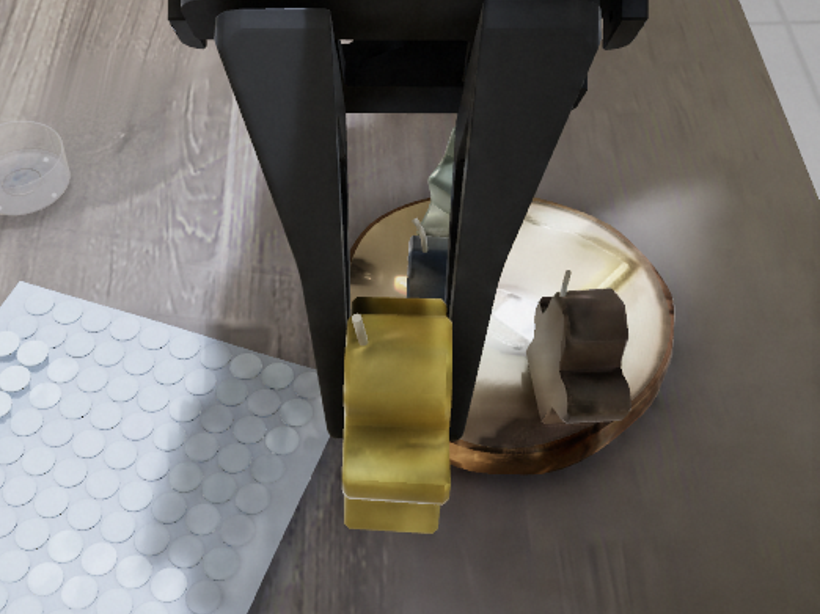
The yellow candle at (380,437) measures 0.02 metres across.
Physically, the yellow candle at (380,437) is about 0.05 metres in length.
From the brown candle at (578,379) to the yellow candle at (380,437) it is 0.11 metres.
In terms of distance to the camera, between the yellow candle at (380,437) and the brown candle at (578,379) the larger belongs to the brown candle.
